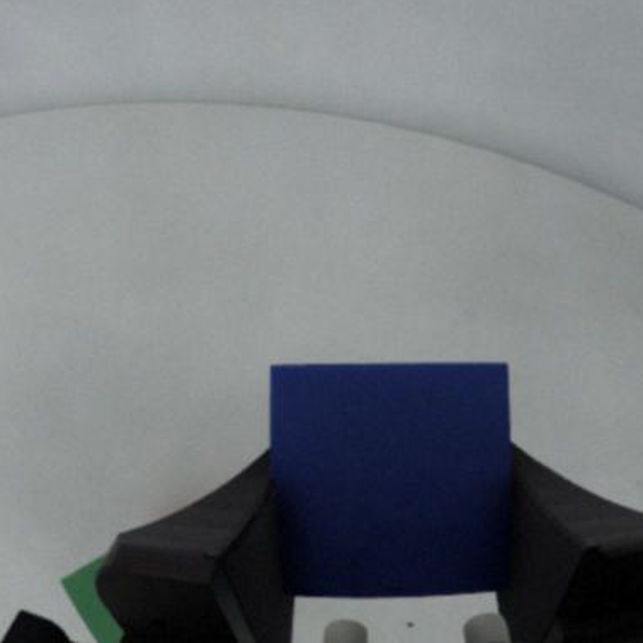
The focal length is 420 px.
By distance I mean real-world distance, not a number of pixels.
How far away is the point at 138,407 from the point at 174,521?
0.745 feet

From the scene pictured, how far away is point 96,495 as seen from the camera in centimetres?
25.4

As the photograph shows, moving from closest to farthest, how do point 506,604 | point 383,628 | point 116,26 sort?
point 506,604, point 383,628, point 116,26

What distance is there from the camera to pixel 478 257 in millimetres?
264

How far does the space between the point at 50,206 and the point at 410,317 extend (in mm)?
327

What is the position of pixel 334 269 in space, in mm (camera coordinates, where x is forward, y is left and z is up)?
(272, -8, 34)

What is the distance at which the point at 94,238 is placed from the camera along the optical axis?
11.92 inches

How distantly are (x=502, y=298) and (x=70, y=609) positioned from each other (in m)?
0.400

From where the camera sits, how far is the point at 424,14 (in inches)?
7.48

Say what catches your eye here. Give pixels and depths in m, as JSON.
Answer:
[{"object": "blue cube", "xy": [378, 438], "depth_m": 0.081}]

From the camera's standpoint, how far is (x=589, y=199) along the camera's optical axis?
267 mm

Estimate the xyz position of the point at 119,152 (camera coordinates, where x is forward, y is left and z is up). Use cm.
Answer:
(32.3, 17.9, 15.1)

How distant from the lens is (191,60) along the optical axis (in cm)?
27.3

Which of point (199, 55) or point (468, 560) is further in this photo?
point (199, 55)

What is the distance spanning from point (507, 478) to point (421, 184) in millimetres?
246

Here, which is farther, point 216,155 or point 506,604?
point 216,155

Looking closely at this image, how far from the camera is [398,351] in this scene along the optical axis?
10.02 inches

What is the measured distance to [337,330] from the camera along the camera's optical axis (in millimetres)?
262
